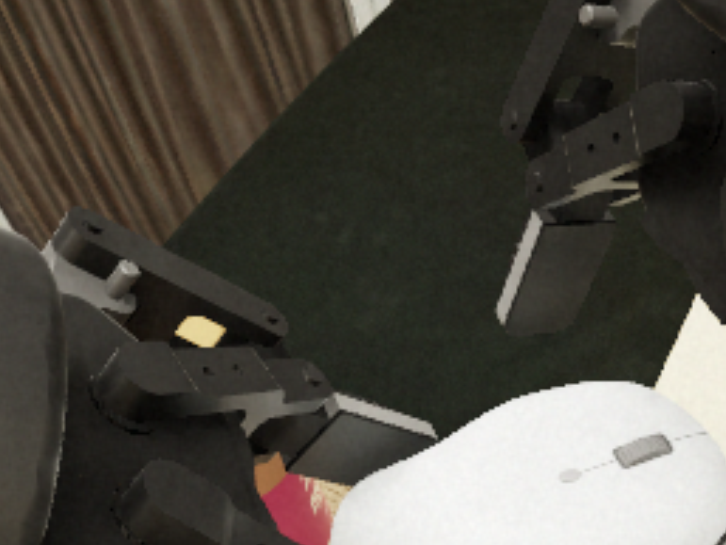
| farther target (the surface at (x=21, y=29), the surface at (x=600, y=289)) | the surface at (x=21, y=29) |
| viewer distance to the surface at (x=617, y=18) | 19.5 centimetres |
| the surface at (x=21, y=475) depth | 10.7 centimetres |
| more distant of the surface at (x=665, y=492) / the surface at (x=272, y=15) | the surface at (x=272, y=15) |
